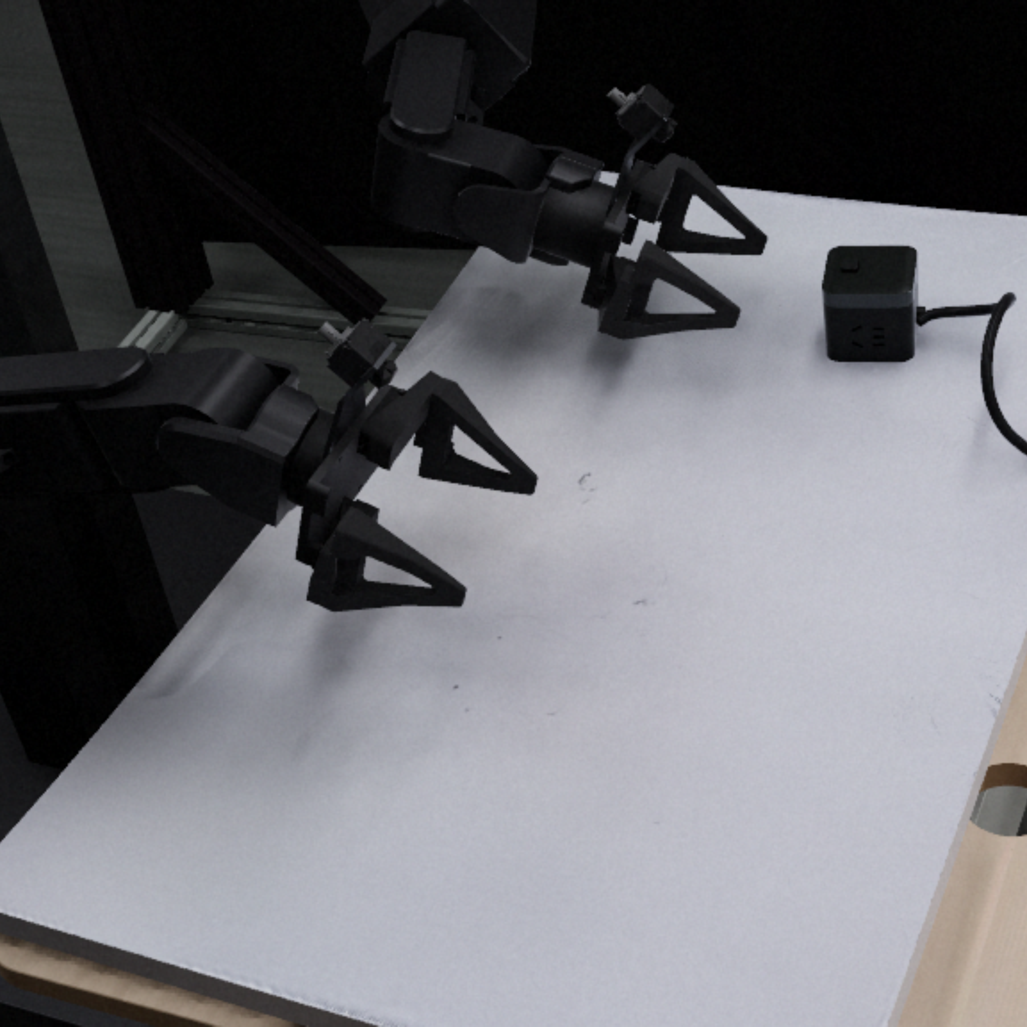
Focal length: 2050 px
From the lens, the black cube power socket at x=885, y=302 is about 1.36 m away.
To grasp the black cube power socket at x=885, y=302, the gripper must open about 0.06 m.
